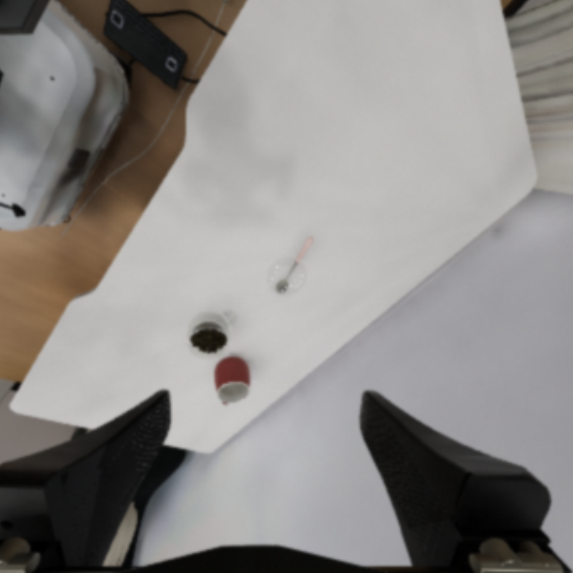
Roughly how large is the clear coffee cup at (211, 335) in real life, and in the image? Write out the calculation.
True size ≈ 11.1 cm
Opposite edges: (211, 309), (211, 359)
Size in the image = 359 − 309 = 50 px
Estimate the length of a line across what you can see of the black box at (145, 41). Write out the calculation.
True size ≈ 11.0 cm
Opposite edges: (132, 57), (157, 28)
Size in the image = √((157 − 132)² + (57 − 28)²) = 38 px
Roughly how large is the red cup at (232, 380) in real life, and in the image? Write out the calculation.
True size ≈ 12.0 cm
Opposite edges: (232, 356), (232, 403)
Size in the image = 403 − 356 = 47 px
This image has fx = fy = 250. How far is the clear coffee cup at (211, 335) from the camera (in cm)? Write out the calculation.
Distance = focal length × true size / size in the image = 250 × 11.1 / 50 = 55.5 cm
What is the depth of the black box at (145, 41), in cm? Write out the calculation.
Distance = focal length × true size / size in the image = 250 × 11.0 / 38 = 72.4 cm
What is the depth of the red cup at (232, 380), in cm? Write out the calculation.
Distance = focal length × true size / size in the image = 250 × 12.0 / 47 = 63.8 cm
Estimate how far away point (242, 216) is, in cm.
45.7
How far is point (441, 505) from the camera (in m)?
0.074
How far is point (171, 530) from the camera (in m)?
0.912
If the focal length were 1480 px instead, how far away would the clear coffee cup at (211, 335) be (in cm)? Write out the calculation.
Distance = focal length × true size / size in the image = 1480 × 11.1 / 50 = 328.6 cm
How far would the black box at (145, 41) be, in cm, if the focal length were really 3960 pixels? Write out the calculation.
Distance = focal length × true size / size in the image = 3960 × 11.0 / 38 = 1146.3 cm
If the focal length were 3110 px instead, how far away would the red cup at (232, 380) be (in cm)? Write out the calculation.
Distance = focal length × true size / size in the image = 3110 × 12.0 / 47 = 794.0 cm
